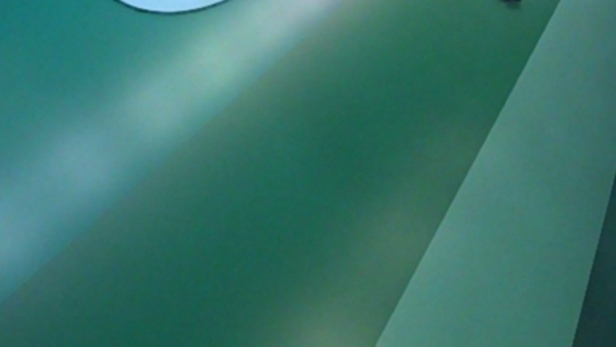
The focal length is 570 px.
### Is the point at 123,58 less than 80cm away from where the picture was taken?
No.

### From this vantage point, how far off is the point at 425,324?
133cm.

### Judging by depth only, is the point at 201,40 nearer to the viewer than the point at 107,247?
No.

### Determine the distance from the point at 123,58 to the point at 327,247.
61cm.

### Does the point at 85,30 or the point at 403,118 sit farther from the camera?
The point at 403,118.

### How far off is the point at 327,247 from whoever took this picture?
129cm.

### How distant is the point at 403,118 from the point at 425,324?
58cm.

